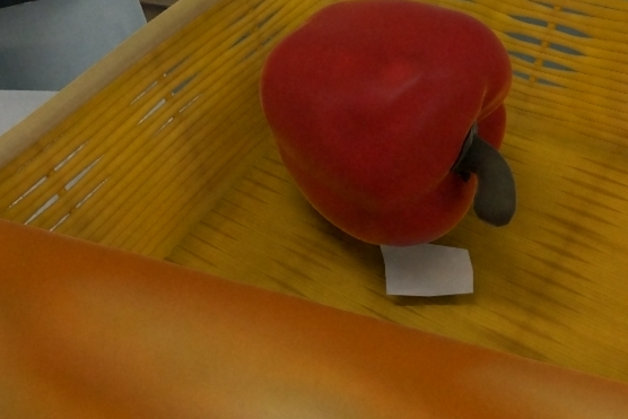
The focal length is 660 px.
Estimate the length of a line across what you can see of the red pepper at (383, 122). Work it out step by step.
Real span ≈ 7.1 cm
Edge pixels: (270, 126), (506, 118)
Apparent span = √((506 − 270)² + (126 − 118)²) = 236 px
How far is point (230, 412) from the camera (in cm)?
11.6
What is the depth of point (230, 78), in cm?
23.8
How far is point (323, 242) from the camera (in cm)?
21.6
